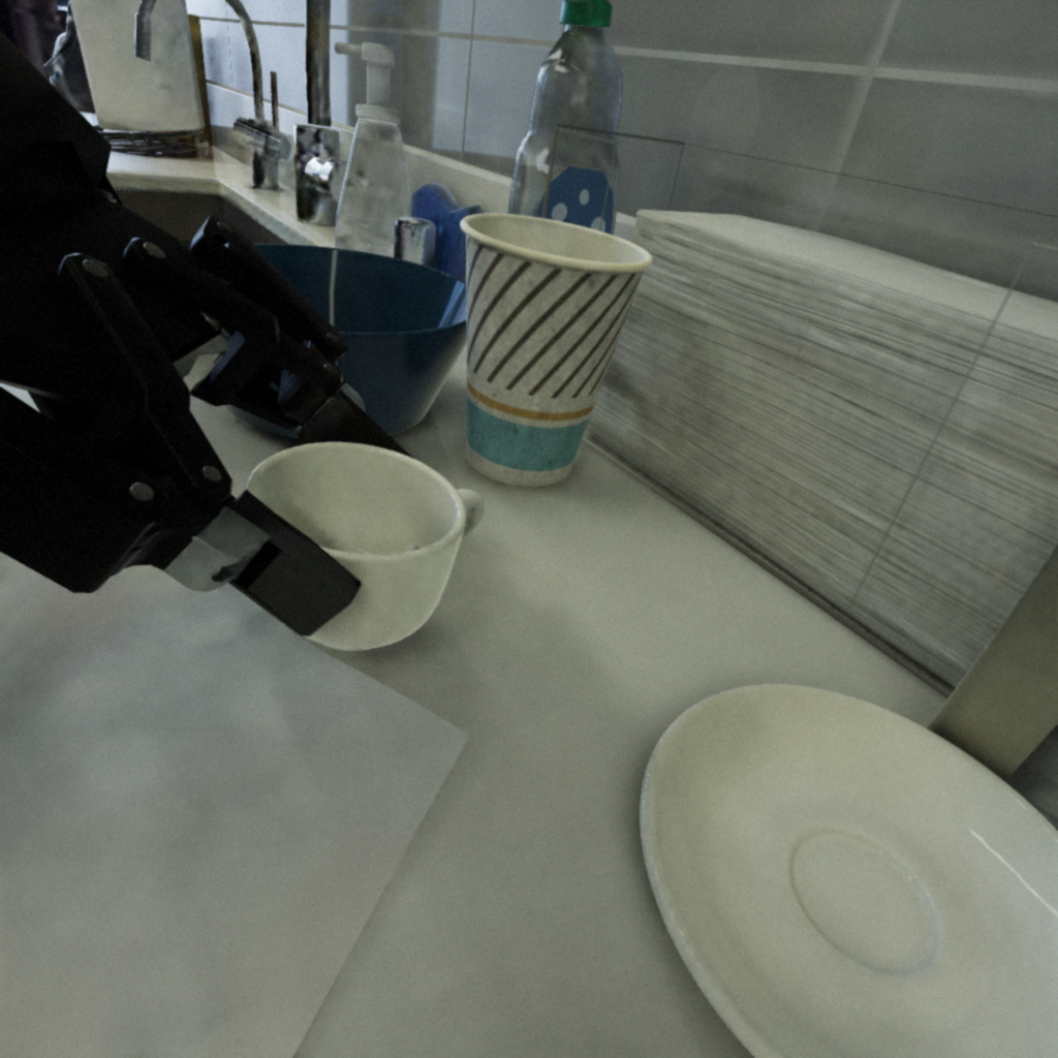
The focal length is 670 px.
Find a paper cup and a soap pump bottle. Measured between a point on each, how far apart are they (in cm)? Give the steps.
Paper cup: at (540, 401), depth ≈ 31.2 cm
Soap pump bottle: at (374, 172), depth ≈ 66.2 cm
Gap across the image ≈ 33.4 cm
Depth gap = 66.2 - 31.2 = 35.0 cm
Straight-line distance = √(gap across the image² + depth gap²) = √(33.4² + 35.0²) = 48.4 cm
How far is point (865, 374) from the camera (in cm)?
26.5
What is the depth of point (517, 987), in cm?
15.1
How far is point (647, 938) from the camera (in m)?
0.164
